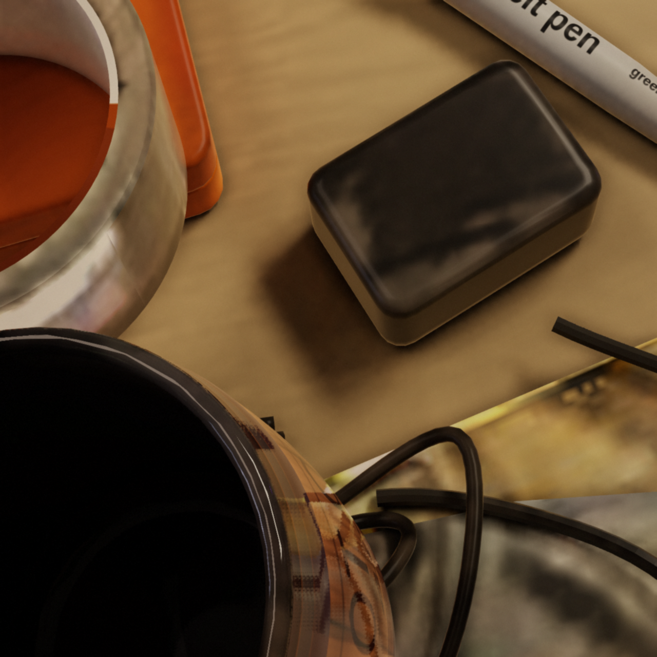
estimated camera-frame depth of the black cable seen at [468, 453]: 33.1 centimeters.
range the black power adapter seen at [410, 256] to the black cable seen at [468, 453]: 4.7 centimeters.
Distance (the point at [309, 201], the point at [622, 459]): 9.3 centimeters.
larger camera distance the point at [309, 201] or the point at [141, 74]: The point at [309, 201].
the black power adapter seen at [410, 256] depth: 34.2 centimeters.
